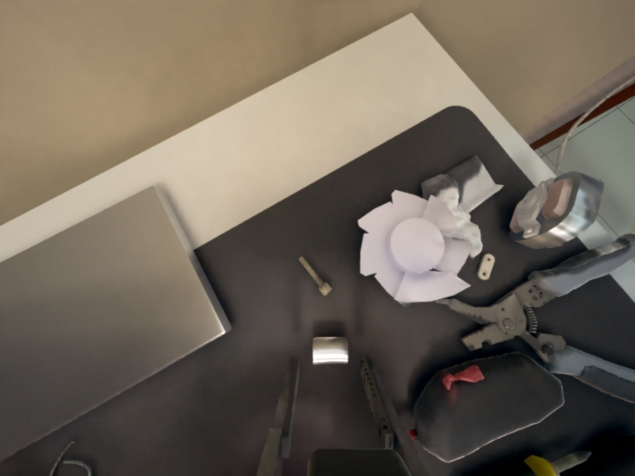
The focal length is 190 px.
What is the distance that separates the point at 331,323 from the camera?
0.573ft

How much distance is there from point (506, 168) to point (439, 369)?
208 millimetres

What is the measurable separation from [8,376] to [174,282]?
0.141 m

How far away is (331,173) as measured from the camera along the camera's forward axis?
0.649 feet

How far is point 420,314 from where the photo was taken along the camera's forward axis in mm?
176

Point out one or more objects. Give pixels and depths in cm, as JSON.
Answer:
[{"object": "flat silver-grey slab", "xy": [108, 285], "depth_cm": 16.4}, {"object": "white impeller", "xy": [413, 245], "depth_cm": 15.6}, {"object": "silver metal cylinder", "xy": [337, 345], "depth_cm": 15.6}, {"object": "small off-white oblong plate", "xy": [487, 267], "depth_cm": 17.9}, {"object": "grey handled wire stripper", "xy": [598, 373], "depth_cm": 15.5}]

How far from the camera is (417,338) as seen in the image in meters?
0.173

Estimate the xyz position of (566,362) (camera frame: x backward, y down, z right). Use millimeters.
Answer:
(-157, 101, 202)

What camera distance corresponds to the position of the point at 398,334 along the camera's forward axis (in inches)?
6.82

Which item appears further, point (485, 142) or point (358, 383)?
point (485, 142)

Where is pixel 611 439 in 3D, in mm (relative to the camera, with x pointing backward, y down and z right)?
(-161, 167, 244)

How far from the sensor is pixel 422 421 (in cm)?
14.2

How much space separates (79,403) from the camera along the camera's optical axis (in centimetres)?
14.7

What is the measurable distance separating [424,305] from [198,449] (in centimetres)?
22.6

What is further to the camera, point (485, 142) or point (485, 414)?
point (485, 142)

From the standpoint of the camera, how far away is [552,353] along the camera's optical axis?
16.0 cm

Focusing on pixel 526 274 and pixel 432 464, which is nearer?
pixel 432 464

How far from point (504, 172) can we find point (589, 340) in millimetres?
168
